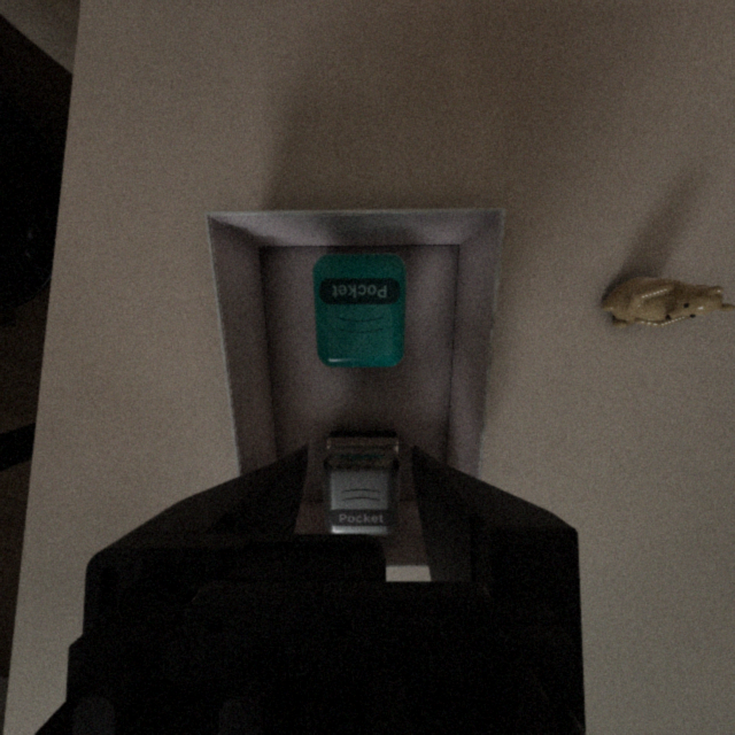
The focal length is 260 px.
Which one's nearer, the beige bear figurine at (639, 304) or the teal case at (348, 303)?

teal case

What's the z-distance of the grey case at (371, 469) from the camera, in cm? Digits only.

12.6

Would a ruler show the teal case at (348, 303) as wider than 8 centimetres? Return a boolean.

false

